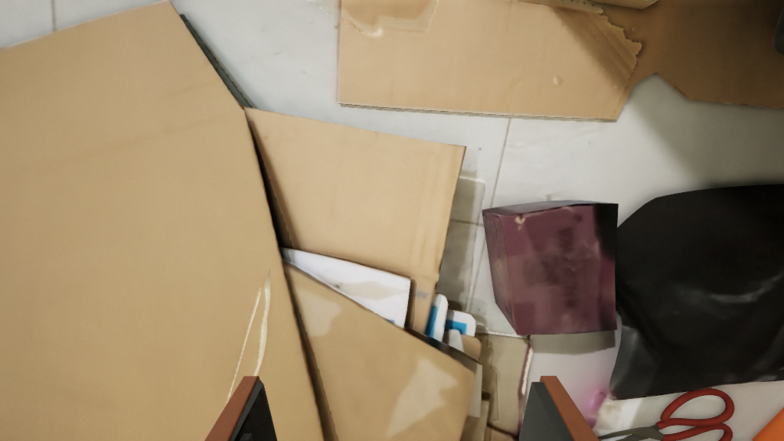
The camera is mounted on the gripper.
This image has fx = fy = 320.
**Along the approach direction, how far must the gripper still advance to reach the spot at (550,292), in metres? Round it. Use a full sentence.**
The approach-axis offset between the TCP and the spot at (550,292) is 0.21 m.

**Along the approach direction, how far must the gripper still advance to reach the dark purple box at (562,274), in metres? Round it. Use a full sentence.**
The approach-axis offset between the TCP and the dark purple box at (562,274) is 0.21 m.

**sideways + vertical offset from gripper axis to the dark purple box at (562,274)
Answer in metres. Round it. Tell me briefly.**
Go 0.17 m to the right and 0.09 m down.

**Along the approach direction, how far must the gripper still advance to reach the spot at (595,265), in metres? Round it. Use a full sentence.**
The approach-axis offset between the TCP and the spot at (595,265) is 0.22 m.

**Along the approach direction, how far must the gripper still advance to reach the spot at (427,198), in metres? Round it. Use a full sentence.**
The approach-axis offset between the TCP and the spot at (427,198) is 0.25 m.

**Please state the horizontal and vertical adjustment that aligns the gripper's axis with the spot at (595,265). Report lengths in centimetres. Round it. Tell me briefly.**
Go 20 cm to the right and 8 cm down.

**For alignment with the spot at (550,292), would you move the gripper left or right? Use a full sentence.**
To center on the spot at (550,292), the arm must translate right.

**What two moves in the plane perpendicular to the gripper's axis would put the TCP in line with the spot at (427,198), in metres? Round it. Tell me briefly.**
You'd move 0.03 m to the right and 0.02 m down.

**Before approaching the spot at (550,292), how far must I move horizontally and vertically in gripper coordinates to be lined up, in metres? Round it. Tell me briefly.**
Shift 0.16 m to the right and 0.11 m down.

